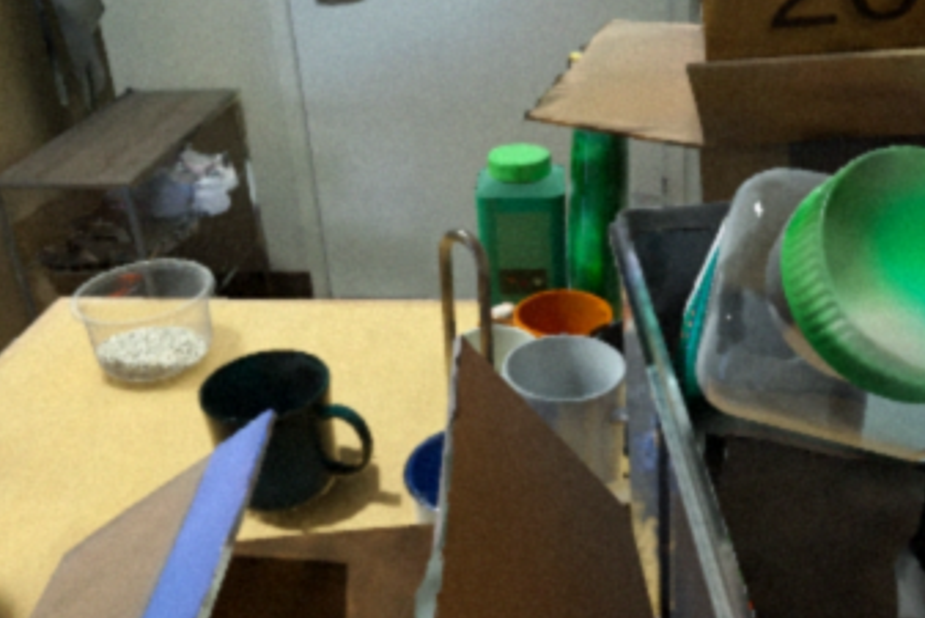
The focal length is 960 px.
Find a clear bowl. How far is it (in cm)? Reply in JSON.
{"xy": [138, 322], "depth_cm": 90.6}
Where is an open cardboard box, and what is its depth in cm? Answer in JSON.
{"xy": [865, 31], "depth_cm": 54.2}
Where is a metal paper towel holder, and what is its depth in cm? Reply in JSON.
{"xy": [473, 248], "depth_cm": 46.4}
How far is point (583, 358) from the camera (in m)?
0.749
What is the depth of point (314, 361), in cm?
79.7
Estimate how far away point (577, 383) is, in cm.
76.0
